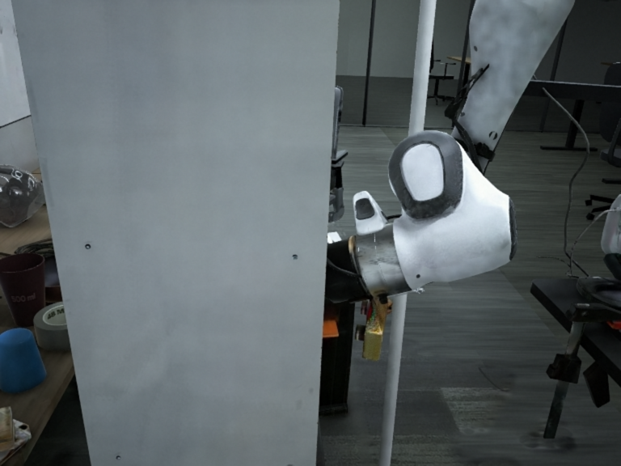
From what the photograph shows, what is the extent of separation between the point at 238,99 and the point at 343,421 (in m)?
1.580

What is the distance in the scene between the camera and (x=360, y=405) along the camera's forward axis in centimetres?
192.5

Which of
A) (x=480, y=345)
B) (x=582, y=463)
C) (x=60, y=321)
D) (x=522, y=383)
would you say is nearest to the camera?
(x=60, y=321)

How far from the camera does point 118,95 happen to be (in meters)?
0.495

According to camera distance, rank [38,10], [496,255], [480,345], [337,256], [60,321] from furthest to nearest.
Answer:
[480,345] > [60,321] > [337,256] > [496,255] > [38,10]

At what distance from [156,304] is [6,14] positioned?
186.4cm

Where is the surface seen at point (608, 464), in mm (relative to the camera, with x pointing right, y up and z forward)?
(980, -762, 1712)

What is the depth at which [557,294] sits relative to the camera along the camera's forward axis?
92.1 cm

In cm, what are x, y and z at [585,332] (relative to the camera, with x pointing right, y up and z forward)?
(42.5, -15.4, 80.7)

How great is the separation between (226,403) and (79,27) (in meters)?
0.438

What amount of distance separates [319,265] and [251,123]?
165 mm

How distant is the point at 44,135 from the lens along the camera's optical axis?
1.684ft

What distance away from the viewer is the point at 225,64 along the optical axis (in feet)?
1.573

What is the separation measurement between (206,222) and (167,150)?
82mm

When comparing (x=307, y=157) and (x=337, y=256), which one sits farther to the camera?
(x=337, y=256)

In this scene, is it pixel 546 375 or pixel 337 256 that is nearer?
pixel 337 256

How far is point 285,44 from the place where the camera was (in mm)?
470

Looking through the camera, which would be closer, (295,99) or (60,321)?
(295,99)

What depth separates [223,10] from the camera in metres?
0.462

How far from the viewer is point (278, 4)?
1.502 feet

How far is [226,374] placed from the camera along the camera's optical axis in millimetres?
616

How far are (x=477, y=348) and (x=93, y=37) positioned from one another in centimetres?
215.7

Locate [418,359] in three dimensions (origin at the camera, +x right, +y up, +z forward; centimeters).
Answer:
(45.6, -53.5, 220.1)
